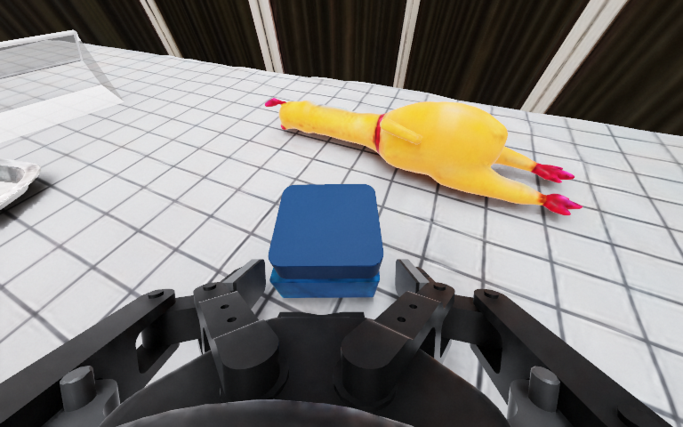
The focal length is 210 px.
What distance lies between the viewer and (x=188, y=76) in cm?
41.5

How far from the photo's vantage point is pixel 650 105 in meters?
0.39

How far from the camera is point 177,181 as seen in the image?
0.23 metres

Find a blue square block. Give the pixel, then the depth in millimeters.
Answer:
(340, 217), 131 millimeters

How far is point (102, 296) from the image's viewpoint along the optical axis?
0.15 metres

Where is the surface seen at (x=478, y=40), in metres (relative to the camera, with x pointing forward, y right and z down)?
(0.585, 0.380, -0.478)

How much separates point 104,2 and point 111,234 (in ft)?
3.79

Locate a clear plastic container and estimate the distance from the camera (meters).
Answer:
(54, 67), 0.344 meters

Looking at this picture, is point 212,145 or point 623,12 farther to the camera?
point 623,12

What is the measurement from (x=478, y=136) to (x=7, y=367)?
0.36 metres

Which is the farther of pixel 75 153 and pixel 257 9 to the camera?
pixel 257 9

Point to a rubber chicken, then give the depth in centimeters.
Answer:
(429, 140), 18.3 centimeters

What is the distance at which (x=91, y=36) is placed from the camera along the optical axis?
791 mm

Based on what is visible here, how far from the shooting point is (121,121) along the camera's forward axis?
31.0 cm

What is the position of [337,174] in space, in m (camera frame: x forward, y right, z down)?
(0.232, -0.004, -0.042)

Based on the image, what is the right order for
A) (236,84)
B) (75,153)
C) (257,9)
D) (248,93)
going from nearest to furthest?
(75,153)
(248,93)
(236,84)
(257,9)

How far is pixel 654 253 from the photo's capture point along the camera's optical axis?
0.554ft

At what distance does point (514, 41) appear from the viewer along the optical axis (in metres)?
0.52

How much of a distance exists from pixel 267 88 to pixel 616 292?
48.3 cm

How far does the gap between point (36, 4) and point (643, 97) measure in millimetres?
1660
